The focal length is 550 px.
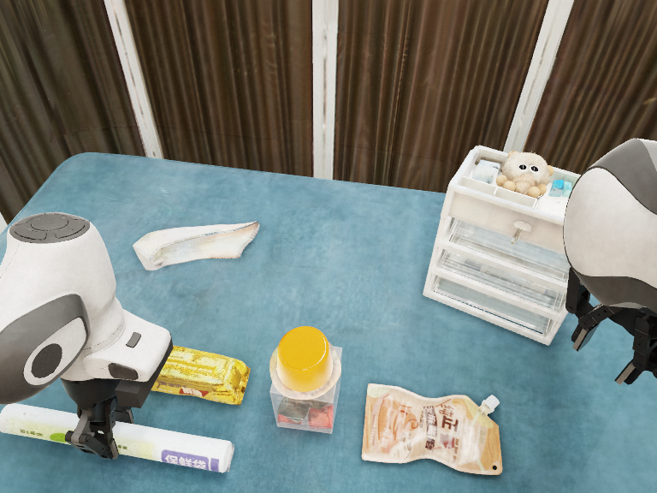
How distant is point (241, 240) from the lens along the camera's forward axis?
1.013 metres

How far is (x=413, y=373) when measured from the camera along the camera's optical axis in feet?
2.740

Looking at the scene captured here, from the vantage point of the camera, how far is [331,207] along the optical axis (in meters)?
1.086

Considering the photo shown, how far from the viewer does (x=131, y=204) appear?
1.083 m

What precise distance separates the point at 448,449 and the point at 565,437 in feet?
0.563

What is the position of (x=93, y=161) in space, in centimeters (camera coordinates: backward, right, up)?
(-117.5, -50.2, 18.2)

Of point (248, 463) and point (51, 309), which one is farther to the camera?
point (248, 463)

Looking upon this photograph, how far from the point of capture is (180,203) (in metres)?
1.088

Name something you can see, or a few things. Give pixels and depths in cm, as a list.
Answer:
- spout pouch [397,430]: 75.1 cm
- plush keychain [528,166]: 79.5 cm
- orange jelly cup [315,360]: 65.6 cm
- clear box [324,406]: 69.4 cm
- gold snack packet [184,367]: 77.9 cm

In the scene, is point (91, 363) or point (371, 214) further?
point (371, 214)

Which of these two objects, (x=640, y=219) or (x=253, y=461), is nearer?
(x=640, y=219)

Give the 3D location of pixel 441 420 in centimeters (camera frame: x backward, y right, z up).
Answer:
(-76.1, 15.7, -24.1)

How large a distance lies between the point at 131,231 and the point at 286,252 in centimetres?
29.7

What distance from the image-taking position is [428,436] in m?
0.746

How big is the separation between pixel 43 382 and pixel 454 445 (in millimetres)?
516

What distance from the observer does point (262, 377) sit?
32.59 inches

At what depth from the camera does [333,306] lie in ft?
3.016

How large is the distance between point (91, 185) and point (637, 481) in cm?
107.0
